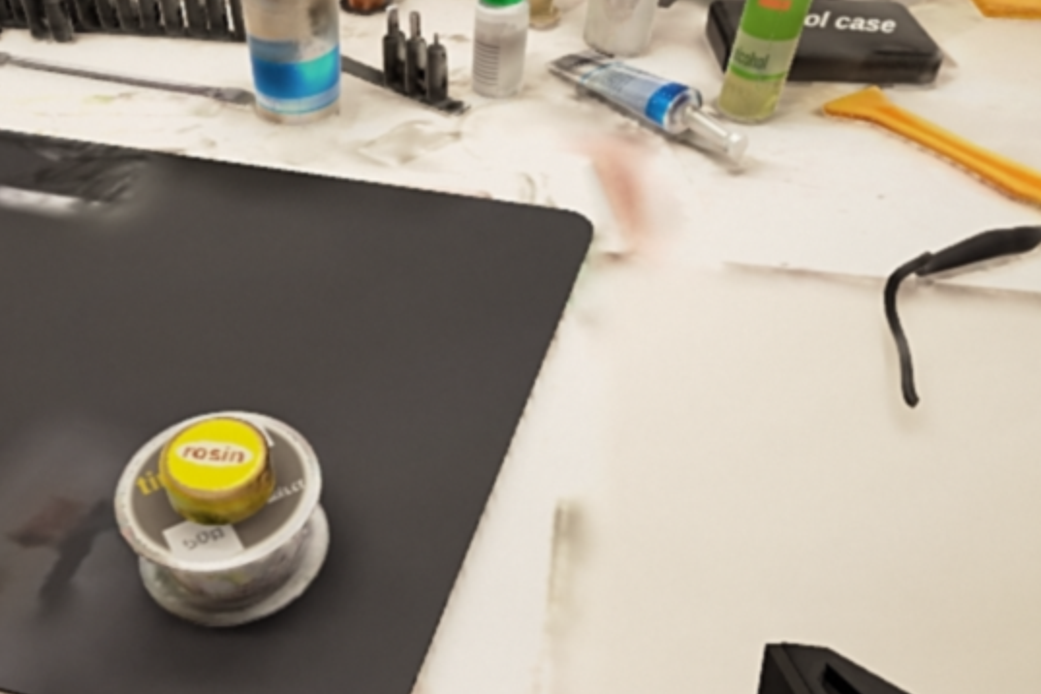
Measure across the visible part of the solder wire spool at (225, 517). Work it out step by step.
Actual size ~ 5.3 cm
Opposite edges: (139, 555), (321, 476)
Size in pixels = sqrt((321 - 139)**2 + (555 - 476)**2) = 198 px
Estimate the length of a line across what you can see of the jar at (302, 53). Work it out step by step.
Actual size ~ 4.3 cm
Opposite edges: (250, 60), (339, 49)
Size in pixels = sqrt((339 - 250)**2 + (60 - 49)**2) = 90 px
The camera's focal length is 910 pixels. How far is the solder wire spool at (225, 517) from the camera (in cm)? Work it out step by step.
Depth = focal length * actual size / size in pixels = 910 * 5.3 / 198 = 24.4 cm
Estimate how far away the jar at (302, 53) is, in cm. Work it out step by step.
Depth = focal length * actual size / size in pixels = 910 * 4.3 / 90 = 43.5 cm
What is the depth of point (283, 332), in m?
0.346
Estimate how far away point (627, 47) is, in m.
0.503
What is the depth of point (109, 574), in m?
0.272
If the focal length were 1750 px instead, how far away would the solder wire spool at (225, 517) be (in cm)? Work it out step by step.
Depth = focal length * actual size / size in pixels = 1750 * 5.3 / 198 = 46.8 cm
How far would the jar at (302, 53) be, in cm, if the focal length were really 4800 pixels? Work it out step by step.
Depth = focal length * actual size / size in pixels = 4800 * 4.3 / 90 = 229.3 cm
